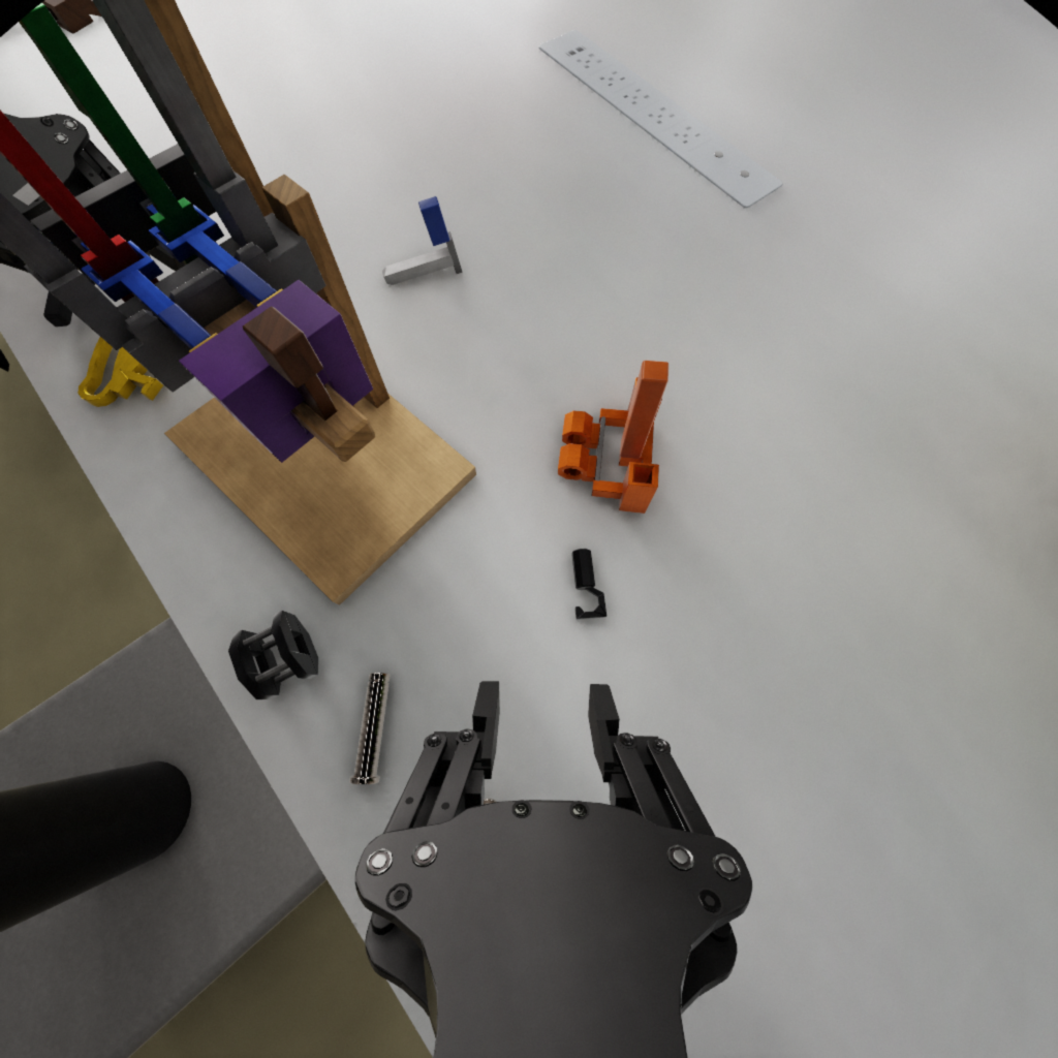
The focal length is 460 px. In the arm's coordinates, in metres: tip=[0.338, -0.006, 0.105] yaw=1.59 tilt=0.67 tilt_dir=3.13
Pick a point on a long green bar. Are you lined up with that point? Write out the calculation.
Long green bar: at (50, 37)
Spot straight below the gripper: (530, 698)
Offset right in the picture ≈ -0.159 m
Offset up in the picture ≈ 0.178 m
Picture right, in the arm's axes = (cos(yaw), sin(yaw)) = (cos(1.59), sin(1.59)) = (-0.019, 1.000)
Picture up, in the arm's axes = (-sin(yaw), cos(yaw)) = (-1.000, -0.019)
Move = offset right · picture right + offset up · picture up = -0.159 · (-0.019, 1.000) + 0.178 · (-1.000, -0.019) = (-0.175, -0.162) m
Target = tip + move = (0.338, -0.006) + (-0.175, -0.162) = (0.163, -0.168) m
Distance to move = √((-0.175)² + (-0.162)²) = 0.238 m
Lined up (within 0.02 m)? 0.238 ≥ 0.02, so no
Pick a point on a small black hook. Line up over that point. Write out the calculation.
Small black hook: at (581, 562)
Spot straight below the gripper: (530, 698)
Offset right in the picture ≈ 0.029 m
Offset up in the picture ≈ 0.082 m
Picture right, in the arm's axes = (cos(yaw), sin(yaw)) = (cos(1.59), sin(1.59)) = (-0.019, 1.000)
Picture up, in the arm's axes = (-sin(yaw), cos(yaw)) = (-1.000, -0.019)
Move = offset right · picture right + offset up · picture up = 0.029 · (-0.019, 1.000) + 0.082 · (-1.000, -0.019) = (-0.083, 0.027) m
Target = tip + move = (0.338, -0.006) + (-0.083, 0.027) = (0.255, 0.021) m
Distance to move = √((-0.083)² + 0.027²) = 0.087 m
Already lined up (within 0.02 m)? 0.087 ≥ 0.02, so no
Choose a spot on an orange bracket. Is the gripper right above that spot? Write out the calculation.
Orange bracket: at (580, 426)
Spot straight below the gripper: (530, 698)
Offset right in the picture ≈ 0.025 m
Offset up in the picture ≈ 0.178 m
Picture right, in the arm's axes = (cos(yaw), sin(yaw)) = (cos(1.59), sin(1.59)) = (-0.019, 1.000)
Picture up, in the arm's axes = (-sin(yaw), cos(yaw)) = (-1.000, -0.019)
Move = offset right · picture right + offset up · picture up = 0.025 · (-0.019, 1.000) + 0.178 · (-1.000, -0.019) = (-0.178, 0.022) m
Target = tip + move = (0.338, -0.006) + (-0.178, 0.022) = (0.160, 0.016) m
Distance to move = √((-0.178)² + 0.022²) = 0.179 m
Lined up (within 0.02 m)? 0.179 ≥ 0.02, so no
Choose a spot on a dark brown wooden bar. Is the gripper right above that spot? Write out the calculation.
Dark brown wooden bar: at (270, 331)
Spot straight below the gripper: (530, 698)
Offset right in the picture ≈ -0.094 m
Offset up in the picture ≈ 0.106 m
Picture right, in the arm's axes = (cos(yaw), sin(yaw)) = (cos(1.59), sin(1.59)) = (-0.019, 1.000)
Picture up, in the arm's axes = (-sin(yaw), cos(yaw)) = (-1.000, -0.019)
Move = offset right · picture right + offset up · picture up = -0.094 · (-0.019, 1.000) + 0.106 · (-1.000, -0.019) = (-0.104, -0.096) m
Target = tip + move = (0.338, -0.006) + (-0.104, -0.096) = (0.234, -0.102) m
Distance to move = √((-0.104)² + (-0.096)²) = 0.142 m
Lined up (within 0.02 m)? 0.142 ≥ 0.02, so no
